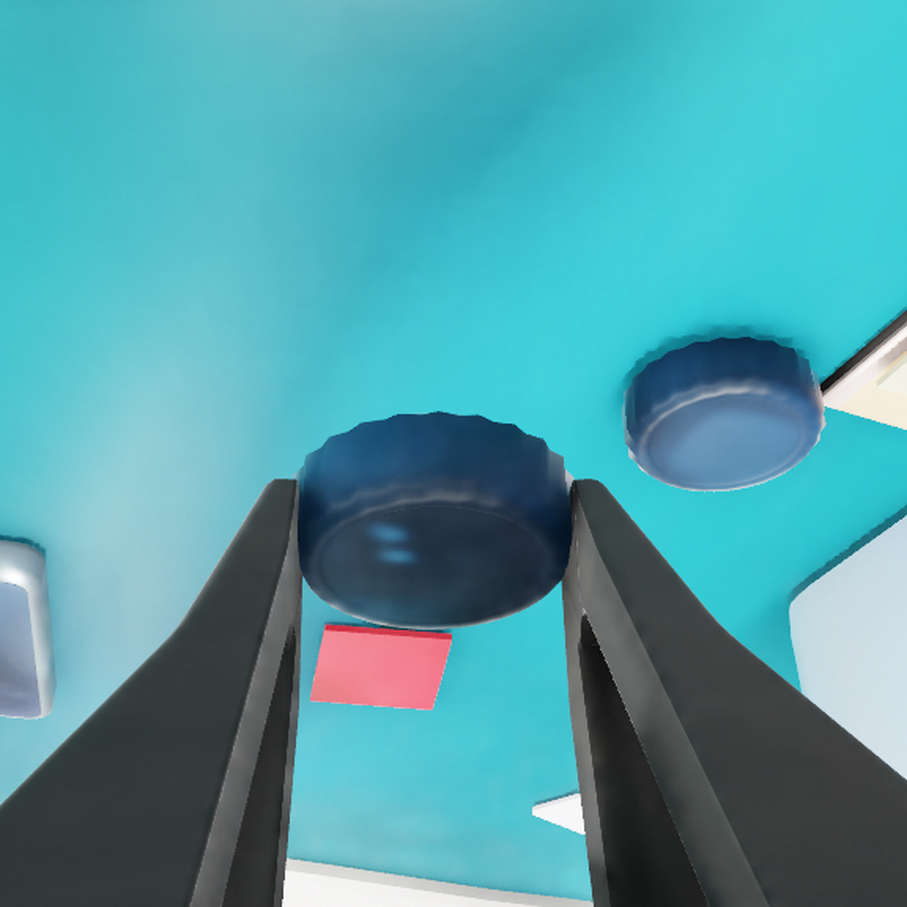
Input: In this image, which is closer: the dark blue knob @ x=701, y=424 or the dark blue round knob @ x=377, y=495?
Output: The dark blue round knob
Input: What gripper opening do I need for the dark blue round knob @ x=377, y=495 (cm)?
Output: ~2.9cm
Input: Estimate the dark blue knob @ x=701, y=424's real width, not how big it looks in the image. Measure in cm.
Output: ~3.2cm
